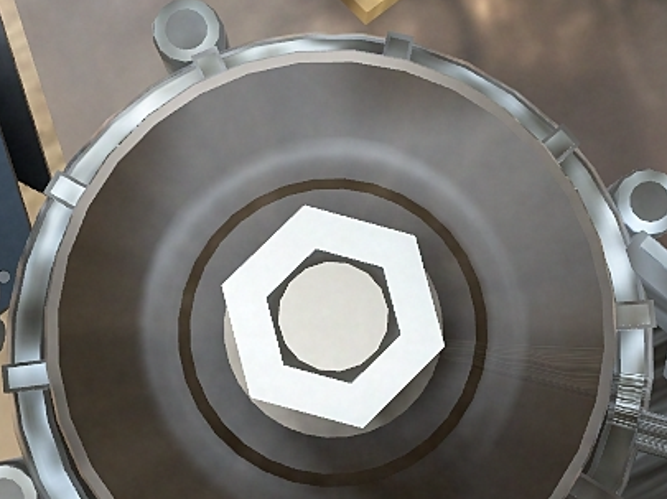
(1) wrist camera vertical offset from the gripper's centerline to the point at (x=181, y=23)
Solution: 26mm up.
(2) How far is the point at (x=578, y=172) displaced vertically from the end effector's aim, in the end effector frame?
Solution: 1mm up.
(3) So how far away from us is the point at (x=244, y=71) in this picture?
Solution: 103mm.
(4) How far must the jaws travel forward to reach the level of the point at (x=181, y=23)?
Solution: 58mm.
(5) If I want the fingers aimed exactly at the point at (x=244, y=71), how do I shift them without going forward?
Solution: 13mm left, then 22mm up.
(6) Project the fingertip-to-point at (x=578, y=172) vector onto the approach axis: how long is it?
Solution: 42mm.
